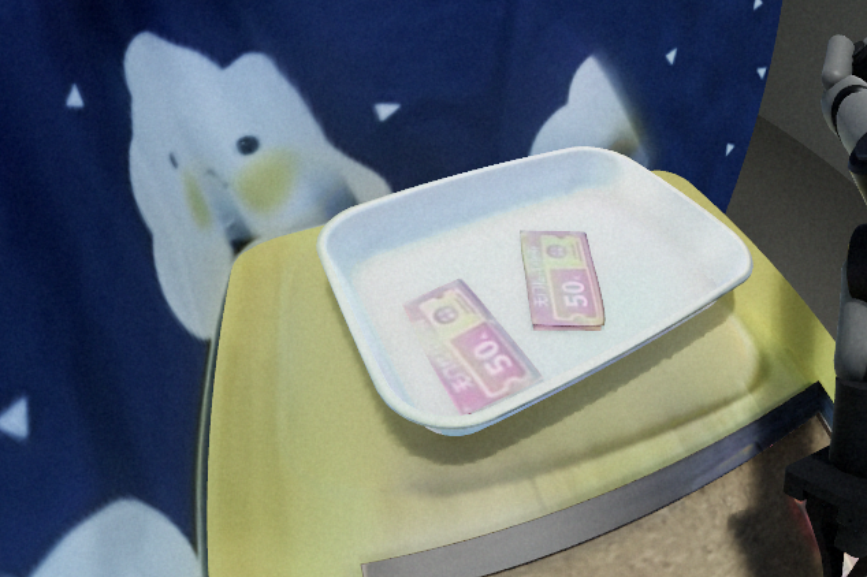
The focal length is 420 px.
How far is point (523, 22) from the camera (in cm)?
34.8
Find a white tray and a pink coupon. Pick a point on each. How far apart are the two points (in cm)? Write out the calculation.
White tray: pixel (632, 248), depth ≈ 40.0 cm
Pink coupon: pixel (460, 326), depth ≈ 34.9 cm
Offset in the image plane ≈ 20.5 cm
Depth offset = 40.0 - 34.9 = 5.1 cm
Straight-line distance = sqrt(offset in the image plane^2 + depth offset^2) = sqrt(20.5^2 + 5.1^2) = 21.1 cm
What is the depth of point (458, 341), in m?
0.339
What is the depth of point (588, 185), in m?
0.468
